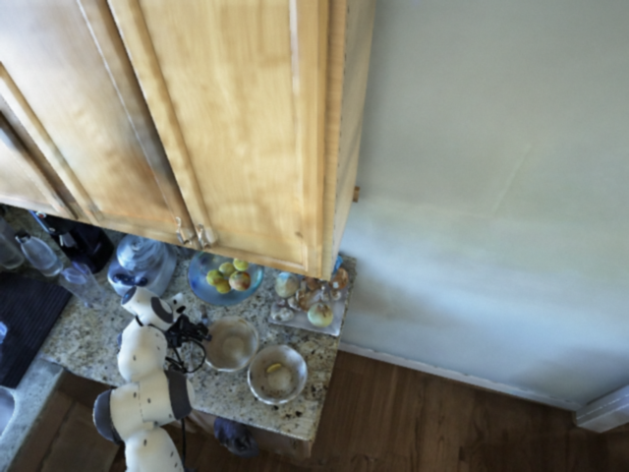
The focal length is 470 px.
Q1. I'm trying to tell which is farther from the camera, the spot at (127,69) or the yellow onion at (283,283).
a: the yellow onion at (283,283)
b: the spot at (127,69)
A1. a

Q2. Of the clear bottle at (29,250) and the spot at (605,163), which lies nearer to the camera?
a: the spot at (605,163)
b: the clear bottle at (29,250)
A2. a

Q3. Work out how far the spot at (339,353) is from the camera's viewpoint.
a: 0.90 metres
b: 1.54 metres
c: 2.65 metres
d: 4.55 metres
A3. c

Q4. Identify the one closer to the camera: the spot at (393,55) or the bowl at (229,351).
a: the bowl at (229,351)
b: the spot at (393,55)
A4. b

